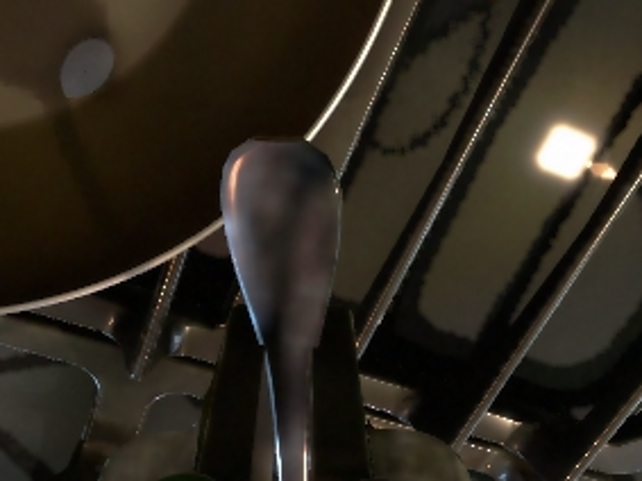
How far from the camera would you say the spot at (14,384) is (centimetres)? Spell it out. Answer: Twenty-seven centimetres
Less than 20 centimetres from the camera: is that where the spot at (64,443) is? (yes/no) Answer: No
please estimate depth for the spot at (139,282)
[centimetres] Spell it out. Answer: Twenty-five centimetres
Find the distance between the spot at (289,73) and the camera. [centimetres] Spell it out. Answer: Fifteen centimetres
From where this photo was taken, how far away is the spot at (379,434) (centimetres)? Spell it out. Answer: Eight centimetres
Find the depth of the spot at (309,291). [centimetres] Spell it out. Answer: Nine centimetres
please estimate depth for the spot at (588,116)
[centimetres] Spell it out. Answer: Twenty-four centimetres
